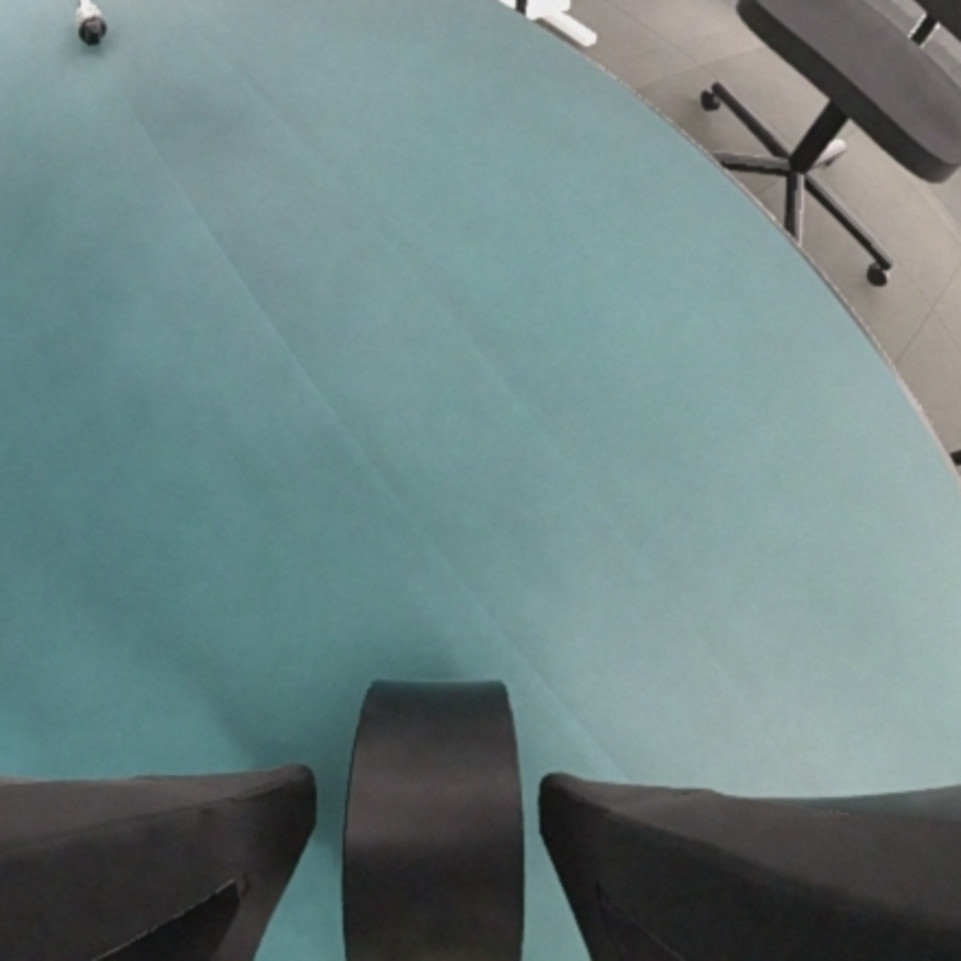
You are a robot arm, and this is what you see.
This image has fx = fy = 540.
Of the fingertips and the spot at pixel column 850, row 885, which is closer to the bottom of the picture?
The spot at pixel column 850, row 885.
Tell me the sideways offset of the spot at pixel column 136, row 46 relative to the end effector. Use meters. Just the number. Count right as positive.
-0.115
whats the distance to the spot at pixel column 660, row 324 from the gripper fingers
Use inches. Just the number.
3.9
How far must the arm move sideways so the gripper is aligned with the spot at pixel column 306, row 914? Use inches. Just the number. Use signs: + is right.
-1.0
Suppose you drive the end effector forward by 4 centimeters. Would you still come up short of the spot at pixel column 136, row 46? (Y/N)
Y.
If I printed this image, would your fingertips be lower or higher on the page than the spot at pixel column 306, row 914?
Higher.
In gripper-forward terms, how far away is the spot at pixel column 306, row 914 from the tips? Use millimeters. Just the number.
14
